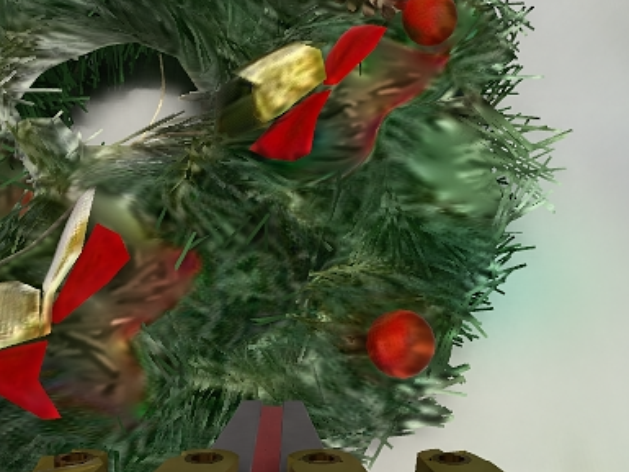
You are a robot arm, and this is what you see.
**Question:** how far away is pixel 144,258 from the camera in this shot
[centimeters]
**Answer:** 28.4 centimeters.

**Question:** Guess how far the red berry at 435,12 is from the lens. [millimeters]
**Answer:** 310 millimeters.

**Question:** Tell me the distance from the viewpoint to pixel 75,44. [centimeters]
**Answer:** 29.8 centimeters.

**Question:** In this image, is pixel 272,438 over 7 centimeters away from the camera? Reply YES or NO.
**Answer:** YES.

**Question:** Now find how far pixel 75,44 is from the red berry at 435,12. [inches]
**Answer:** 5.7 inches.

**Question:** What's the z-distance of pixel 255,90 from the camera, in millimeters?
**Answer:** 289 millimeters.

